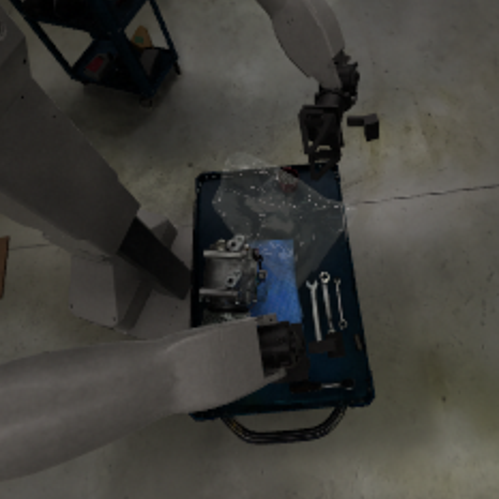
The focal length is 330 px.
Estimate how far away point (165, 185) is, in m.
1.856
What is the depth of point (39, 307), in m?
1.625
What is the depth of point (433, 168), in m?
1.826
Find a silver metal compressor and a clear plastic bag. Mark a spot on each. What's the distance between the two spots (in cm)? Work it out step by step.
Silver metal compressor: at (221, 268), depth ≈ 68.2 cm
Clear plastic bag: at (273, 215), depth ≈ 85.9 cm
Gap across the image ≈ 16.5 cm
Depth gap = 85.9 - 68.2 = 17.7 cm
Straight-line distance = √(gap across the image² + depth gap²) = √(16.5² + 17.7²) = 24.2 cm
